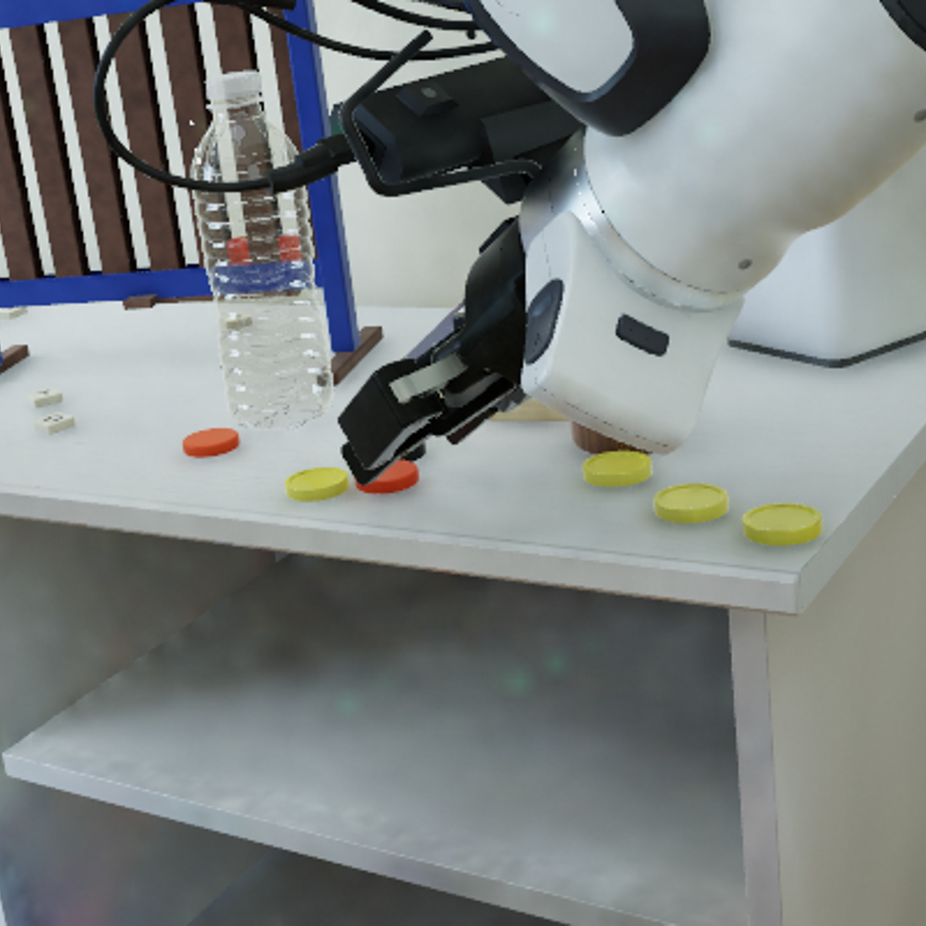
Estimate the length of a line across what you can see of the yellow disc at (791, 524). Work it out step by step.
Physical span ≈ 3.1 cm
Endpoints: (743, 524), (821, 524)
Span in pixels = 821 − 743 = 78 px
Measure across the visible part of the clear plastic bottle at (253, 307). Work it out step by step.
Physical span ≈ 5.6 cm
Endpoints: (217, 313), (316, 299)
Span in pixels = √((316 − 217)² + (313 − 299)²) = 100 px
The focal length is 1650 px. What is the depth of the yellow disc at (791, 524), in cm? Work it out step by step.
Distance from the camera = focal length × physical span / span in pixels = 1650 × 3.1 / 78 = 65.6 cm
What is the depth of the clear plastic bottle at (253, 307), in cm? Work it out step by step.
Distance from the camera = focal length × physical span / span in pixels = 1650 × 5.6 / 100 = 92.4 cm
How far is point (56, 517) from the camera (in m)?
0.890
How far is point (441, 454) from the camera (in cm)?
85.0
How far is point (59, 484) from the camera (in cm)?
89.7
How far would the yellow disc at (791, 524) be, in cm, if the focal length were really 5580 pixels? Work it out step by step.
Distance from the camera = focal length × physical span / span in pixels = 5580 × 3.1 / 78 = 221.8 cm
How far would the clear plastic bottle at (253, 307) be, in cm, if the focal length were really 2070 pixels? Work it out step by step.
Distance from the camera = focal length × physical span / span in pixels = 2070 × 5.6 / 100 = 115.9 cm
